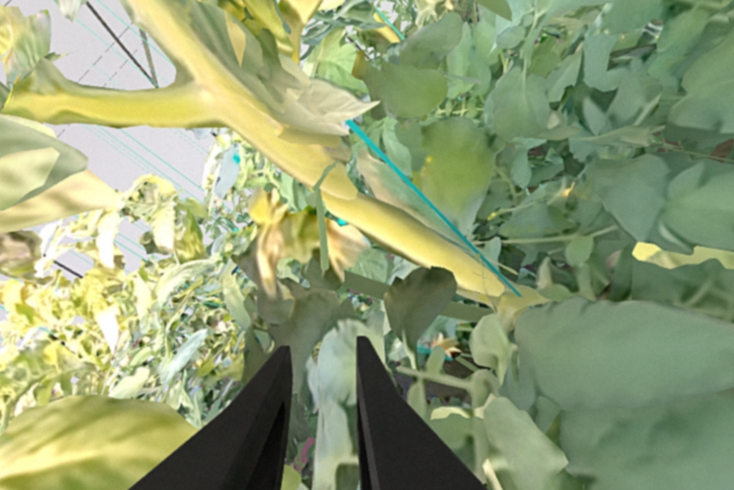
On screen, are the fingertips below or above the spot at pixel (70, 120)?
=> Below
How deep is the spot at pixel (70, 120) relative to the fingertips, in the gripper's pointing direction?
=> 1.6 inches
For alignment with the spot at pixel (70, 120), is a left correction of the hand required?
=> Yep
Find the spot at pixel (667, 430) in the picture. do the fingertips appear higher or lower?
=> Higher
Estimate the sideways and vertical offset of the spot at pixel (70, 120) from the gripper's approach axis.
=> Left by 3.1 inches / up by 2.3 inches
